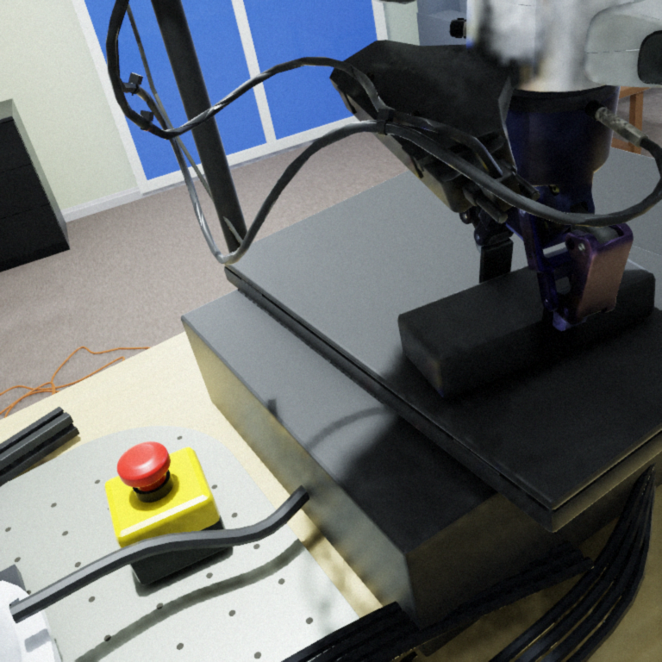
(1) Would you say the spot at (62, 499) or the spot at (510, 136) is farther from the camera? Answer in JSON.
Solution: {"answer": "spot at (62, 499)"}
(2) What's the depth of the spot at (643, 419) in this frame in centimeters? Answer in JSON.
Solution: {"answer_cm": 42.2}
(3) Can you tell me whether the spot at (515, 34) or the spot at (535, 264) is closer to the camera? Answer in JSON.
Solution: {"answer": "spot at (515, 34)"}
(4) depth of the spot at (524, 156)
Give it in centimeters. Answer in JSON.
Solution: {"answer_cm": 38.2}
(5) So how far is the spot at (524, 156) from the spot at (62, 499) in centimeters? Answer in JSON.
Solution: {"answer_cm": 48.9}
